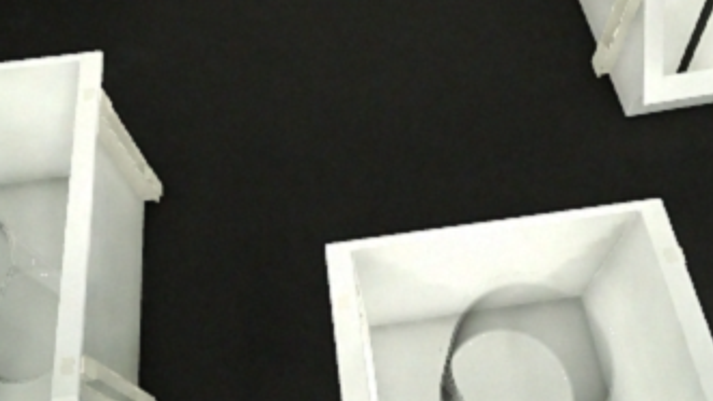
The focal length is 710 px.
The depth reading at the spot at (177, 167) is 46.2 centimetres.
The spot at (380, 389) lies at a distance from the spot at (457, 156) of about 15.4 centimetres.
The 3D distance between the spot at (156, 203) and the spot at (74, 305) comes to 15.0 centimetres.
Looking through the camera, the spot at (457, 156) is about 45.5 centimetres away.
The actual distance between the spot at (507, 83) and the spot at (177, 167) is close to 22.6 centimetres.
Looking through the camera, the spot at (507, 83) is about 47.7 centimetres away.
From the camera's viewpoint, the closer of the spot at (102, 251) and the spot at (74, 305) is the spot at (74, 305).
